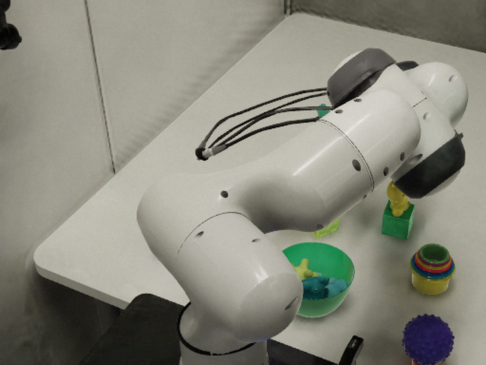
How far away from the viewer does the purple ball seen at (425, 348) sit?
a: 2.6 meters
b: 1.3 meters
b
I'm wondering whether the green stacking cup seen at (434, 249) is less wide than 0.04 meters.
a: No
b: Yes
a
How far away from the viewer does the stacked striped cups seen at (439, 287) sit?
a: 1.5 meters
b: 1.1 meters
a
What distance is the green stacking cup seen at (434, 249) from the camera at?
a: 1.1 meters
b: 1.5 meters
b
